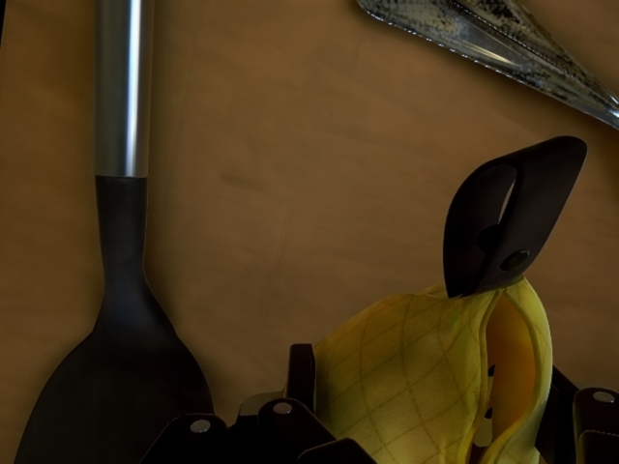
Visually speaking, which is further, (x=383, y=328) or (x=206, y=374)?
(x=206, y=374)

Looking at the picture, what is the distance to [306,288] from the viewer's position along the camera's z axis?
0.741ft

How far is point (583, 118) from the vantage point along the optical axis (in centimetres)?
21.3

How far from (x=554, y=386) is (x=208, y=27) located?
17.7 centimetres

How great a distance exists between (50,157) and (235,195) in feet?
0.261

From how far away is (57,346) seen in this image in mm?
229

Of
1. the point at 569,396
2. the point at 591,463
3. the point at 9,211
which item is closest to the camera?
the point at 591,463

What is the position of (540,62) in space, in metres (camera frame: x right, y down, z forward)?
(0.092, -0.068, 0.198)

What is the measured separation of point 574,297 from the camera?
0.230m

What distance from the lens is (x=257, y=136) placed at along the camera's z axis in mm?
211

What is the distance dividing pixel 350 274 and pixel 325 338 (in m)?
0.059

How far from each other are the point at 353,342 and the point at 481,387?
37 mm

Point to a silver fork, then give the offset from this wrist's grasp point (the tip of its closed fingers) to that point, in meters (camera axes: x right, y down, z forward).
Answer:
(500, 49), offset (0.045, -0.116, 0.033)

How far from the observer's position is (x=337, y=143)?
8.37 inches

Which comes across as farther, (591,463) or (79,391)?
(79,391)

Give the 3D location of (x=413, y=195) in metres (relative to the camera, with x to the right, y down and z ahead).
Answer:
(0.046, -0.016, 0.218)

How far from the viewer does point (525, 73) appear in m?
0.199

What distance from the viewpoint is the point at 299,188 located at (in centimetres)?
21.6
